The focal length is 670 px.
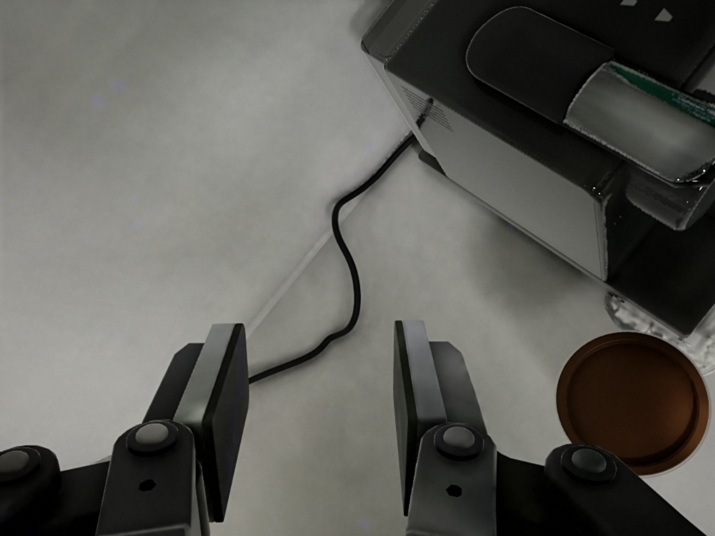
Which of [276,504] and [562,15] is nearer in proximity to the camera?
[562,15]

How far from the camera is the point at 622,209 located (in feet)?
1.527

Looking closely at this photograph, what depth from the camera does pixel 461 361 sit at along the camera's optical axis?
13.4 centimetres

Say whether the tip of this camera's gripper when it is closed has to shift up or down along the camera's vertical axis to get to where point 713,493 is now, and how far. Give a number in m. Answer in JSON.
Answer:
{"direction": "down", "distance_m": 0.164}

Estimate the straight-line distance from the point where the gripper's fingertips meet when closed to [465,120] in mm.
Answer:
345

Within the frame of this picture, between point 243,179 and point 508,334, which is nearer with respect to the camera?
point 243,179

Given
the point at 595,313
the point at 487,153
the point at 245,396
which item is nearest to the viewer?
the point at 245,396

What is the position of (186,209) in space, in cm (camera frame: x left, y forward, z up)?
(14.2, 55.7, 4.9)

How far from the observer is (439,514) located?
0.291 ft

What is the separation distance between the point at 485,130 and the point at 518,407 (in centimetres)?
28.7

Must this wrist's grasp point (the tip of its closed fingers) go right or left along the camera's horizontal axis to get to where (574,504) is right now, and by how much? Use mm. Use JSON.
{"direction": "right", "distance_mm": 37}

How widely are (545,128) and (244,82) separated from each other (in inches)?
9.19

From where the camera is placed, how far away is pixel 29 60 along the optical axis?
388 mm

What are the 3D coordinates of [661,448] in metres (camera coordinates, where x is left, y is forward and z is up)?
(-0.207, 0.456, -0.123)

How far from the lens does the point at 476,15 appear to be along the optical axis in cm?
46.9

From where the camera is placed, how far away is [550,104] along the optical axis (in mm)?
417

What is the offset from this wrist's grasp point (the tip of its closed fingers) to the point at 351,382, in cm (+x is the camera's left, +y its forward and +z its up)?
(-0.1, 53.6, -9.7)

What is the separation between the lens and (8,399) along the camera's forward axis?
542 millimetres

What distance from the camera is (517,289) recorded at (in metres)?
0.650

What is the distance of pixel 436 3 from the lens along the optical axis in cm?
48.5

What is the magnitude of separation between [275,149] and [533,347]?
0.987 feet

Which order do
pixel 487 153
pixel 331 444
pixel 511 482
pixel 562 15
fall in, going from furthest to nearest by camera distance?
1. pixel 331 444
2. pixel 487 153
3. pixel 562 15
4. pixel 511 482

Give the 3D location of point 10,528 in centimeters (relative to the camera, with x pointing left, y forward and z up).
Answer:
(4.7, 9.0, -3.5)

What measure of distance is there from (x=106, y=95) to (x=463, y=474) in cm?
41.2

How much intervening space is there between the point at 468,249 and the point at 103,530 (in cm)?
61.2

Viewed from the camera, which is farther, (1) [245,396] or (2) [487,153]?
(2) [487,153]

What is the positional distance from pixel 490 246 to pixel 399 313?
0.115 meters
